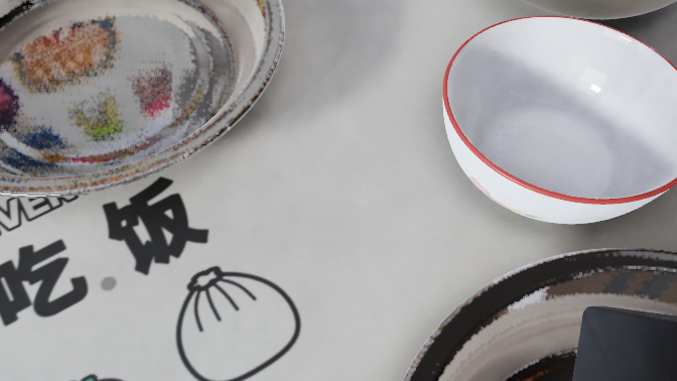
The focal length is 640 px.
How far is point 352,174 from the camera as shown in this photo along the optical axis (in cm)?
24.6

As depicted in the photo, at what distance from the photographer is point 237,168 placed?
24.5 centimetres

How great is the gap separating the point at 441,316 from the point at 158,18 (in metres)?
0.183

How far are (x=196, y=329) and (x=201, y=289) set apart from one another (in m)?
0.014

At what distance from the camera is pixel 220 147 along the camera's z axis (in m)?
0.251

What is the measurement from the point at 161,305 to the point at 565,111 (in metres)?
0.172

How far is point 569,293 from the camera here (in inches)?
7.72

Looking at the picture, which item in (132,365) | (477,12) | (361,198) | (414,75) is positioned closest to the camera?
(132,365)

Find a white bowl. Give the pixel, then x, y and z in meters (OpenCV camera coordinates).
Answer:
(523,121), at (0.071, -0.027, 0.259)

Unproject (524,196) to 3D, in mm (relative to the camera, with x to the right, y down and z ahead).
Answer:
(58, 2, 209)

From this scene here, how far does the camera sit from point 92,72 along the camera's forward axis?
0.268 meters

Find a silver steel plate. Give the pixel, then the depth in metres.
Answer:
[141,37], 0.281 metres

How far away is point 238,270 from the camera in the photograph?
220 millimetres

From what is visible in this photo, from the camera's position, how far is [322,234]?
0.755 ft

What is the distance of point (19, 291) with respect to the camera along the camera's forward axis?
0.210m

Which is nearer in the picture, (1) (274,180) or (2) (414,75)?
(1) (274,180)

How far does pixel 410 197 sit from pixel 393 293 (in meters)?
0.041

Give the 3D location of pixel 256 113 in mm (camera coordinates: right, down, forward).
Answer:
(-34, -31, 262)

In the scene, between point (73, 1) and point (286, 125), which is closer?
point (286, 125)
